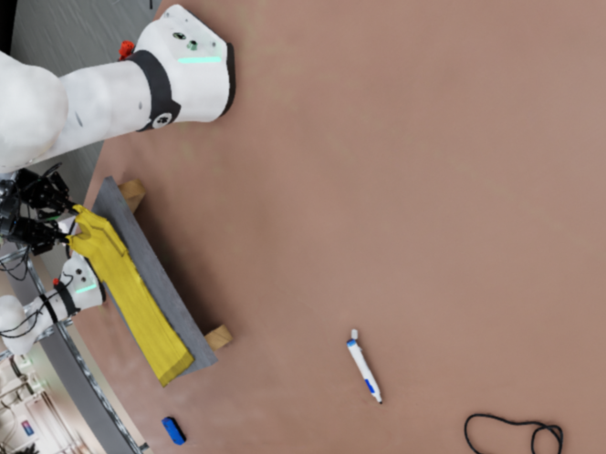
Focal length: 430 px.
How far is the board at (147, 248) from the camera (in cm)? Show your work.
Real size ≈ 48.2 cm
Edge pixels: (110, 176), (209, 366)
Size in pixels = √((209 − 110)² + (366 − 176)²) = 214 px
Distance from the camera = focal length × real size / size in pixels = 430 × 48.2 / 214 = 96.9 cm
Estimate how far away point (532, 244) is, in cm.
43.9
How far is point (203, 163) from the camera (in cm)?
81.2
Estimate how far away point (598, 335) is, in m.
0.41
